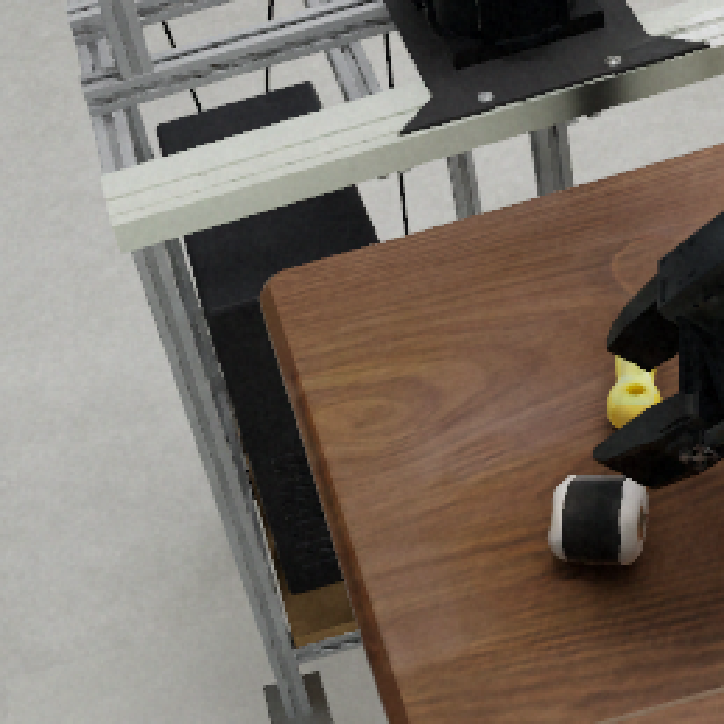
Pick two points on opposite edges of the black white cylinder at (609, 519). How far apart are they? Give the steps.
True size: about 3.7 cm
Edges: (551, 519), (645, 519)
Size in the image = 645 - 551 = 94 px
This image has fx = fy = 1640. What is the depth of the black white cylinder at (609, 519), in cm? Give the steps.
Distance from the camera = focal length * true size / size in the image = 1640 * 3.7 / 94 = 64.6 cm
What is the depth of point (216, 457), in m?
1.140
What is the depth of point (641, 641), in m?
0.637
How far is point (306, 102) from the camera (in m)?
1.267
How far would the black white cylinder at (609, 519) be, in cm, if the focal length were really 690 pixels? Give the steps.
Distance from the camera = focal length * true size / size in the image = 690 * 3.7 / 94 = 27.2 cm
